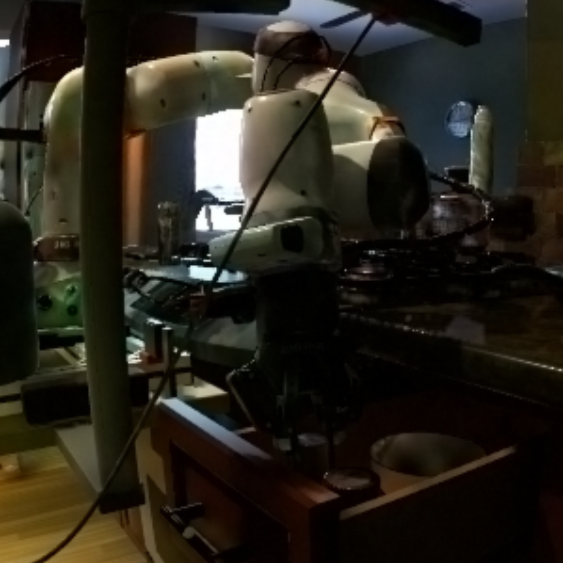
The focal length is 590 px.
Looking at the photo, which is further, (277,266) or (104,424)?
(277,266)

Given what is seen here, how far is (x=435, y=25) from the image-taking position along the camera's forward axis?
448mm

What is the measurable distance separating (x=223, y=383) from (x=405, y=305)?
0.350 meters

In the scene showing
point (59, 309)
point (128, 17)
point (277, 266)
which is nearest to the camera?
point (128, 17)

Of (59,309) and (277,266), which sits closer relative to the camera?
(277,266)

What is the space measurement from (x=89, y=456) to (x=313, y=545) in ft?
0.857

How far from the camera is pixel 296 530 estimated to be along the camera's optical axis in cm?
34.0

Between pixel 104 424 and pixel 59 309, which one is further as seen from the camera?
pixel 59 309

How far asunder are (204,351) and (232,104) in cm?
42.0

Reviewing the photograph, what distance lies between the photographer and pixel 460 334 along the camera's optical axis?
53.2cm

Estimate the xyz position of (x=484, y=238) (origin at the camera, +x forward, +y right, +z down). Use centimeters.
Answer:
(98.1, 34.9, -8.1)

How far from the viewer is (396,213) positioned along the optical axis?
567 millimetres

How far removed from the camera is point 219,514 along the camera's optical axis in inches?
17.34

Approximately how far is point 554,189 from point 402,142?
2.135 feet

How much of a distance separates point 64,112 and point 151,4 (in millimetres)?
415

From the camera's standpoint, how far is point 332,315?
19.55 inches

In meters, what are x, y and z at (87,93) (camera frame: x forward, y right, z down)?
(0.395, -0.140, -0.136)

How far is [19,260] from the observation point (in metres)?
0.610

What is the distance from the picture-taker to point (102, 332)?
410mm

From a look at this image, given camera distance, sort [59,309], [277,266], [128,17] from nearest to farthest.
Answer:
1. [128,17]
2. [277,266]
3. [59,309]

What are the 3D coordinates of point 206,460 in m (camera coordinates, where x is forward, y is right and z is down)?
(0.446, -0.061, 0.138)

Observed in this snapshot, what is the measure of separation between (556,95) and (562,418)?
33.45 inches

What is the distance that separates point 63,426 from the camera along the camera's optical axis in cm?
58.2
